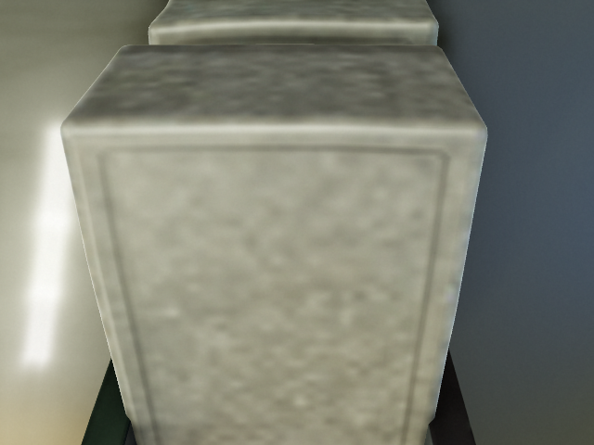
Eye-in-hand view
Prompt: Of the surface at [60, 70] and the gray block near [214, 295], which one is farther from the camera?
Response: The surface at [60, 70] is more distant.

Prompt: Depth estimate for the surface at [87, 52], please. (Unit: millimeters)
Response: The surface at [87, 52] sits about 132 mm away.

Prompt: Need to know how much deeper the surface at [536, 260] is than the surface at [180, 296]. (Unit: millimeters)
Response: Depth difference is 81 mm.

